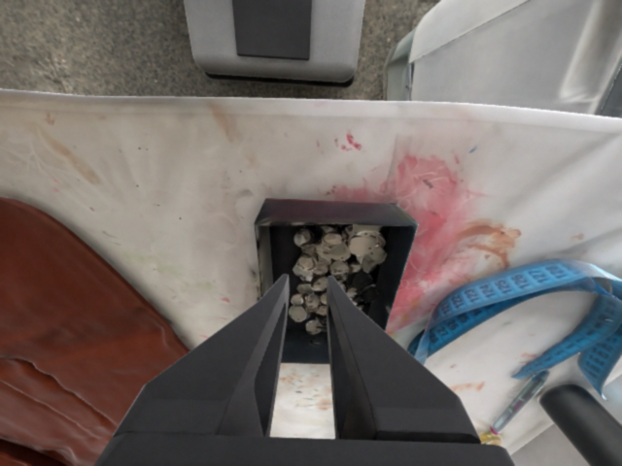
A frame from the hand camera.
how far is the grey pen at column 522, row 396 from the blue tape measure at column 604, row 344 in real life 9.7 centimetres
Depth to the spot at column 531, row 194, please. 12.9 centimetres
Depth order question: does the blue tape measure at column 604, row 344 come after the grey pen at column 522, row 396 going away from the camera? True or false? false
